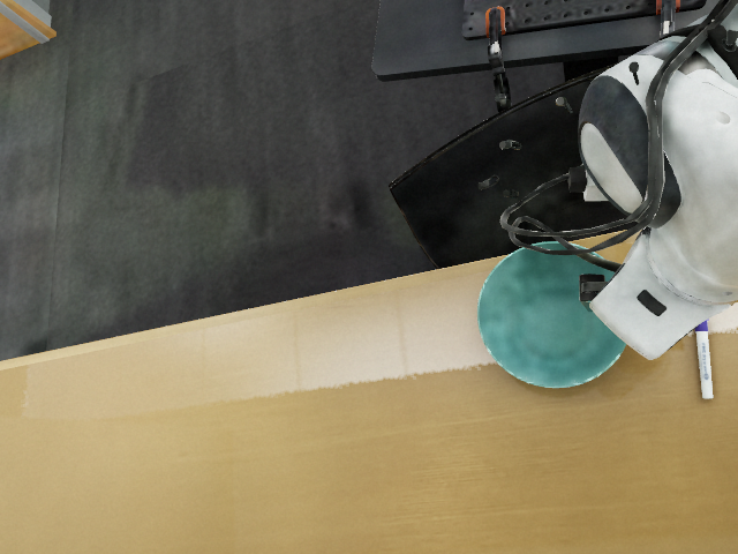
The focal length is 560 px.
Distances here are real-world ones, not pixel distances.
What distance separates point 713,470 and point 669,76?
0.468 m

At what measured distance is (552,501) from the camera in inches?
25.79

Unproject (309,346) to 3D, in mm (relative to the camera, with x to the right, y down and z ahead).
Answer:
(-86, 101, 813)

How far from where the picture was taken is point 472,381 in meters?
0.723

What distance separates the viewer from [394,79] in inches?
33.50

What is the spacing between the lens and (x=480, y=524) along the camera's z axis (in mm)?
674

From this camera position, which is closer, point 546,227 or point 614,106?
point 614,106

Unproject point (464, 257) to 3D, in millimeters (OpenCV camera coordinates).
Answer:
(139, -28, 825)

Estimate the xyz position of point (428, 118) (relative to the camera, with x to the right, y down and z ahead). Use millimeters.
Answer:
(188, -501, 1779)

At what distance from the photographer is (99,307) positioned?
6.640ft

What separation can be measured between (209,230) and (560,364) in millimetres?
1516

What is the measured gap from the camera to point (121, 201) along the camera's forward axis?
6.986 ft

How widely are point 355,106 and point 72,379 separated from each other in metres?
1.281

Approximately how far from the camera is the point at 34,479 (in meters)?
0.914

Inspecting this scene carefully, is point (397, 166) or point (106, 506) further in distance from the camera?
point (397, 166)

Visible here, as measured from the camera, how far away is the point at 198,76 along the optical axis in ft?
7.121

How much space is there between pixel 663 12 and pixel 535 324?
41.8cm

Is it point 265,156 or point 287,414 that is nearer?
point 287,414

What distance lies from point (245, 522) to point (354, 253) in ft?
3.461

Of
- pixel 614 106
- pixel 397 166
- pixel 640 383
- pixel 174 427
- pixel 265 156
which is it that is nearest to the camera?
pixel 614 106

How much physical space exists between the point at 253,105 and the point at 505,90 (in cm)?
140.8

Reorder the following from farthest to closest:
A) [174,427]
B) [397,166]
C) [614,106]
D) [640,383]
[397,166], [174,427], [640,383], [614,106]

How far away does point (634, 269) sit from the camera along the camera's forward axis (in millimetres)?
433
